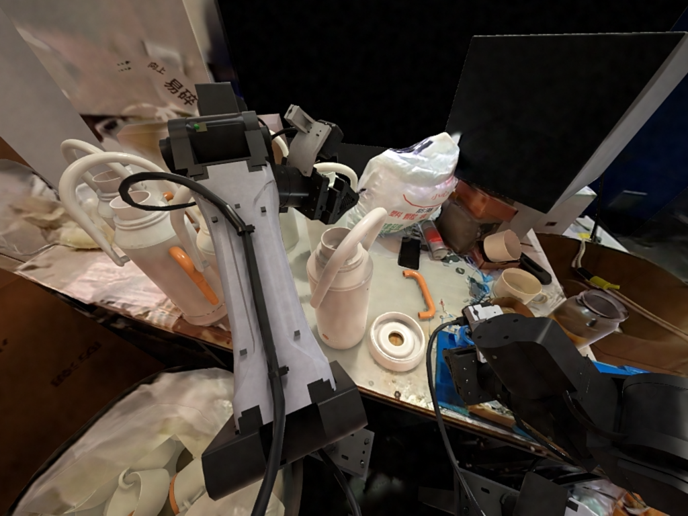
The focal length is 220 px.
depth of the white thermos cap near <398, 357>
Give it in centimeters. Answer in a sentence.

Looking through the camera, the white thermos cap near <398, 357> is about 58.9 cm away.

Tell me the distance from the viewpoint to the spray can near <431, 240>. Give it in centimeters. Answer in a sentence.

By my estimate, the spray can near <431, 240> is 87.9 cm from the camera.

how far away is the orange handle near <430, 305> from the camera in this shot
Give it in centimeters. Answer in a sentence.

The orange handle near <430, 305> appears at a camera distance of 70.0 cm.

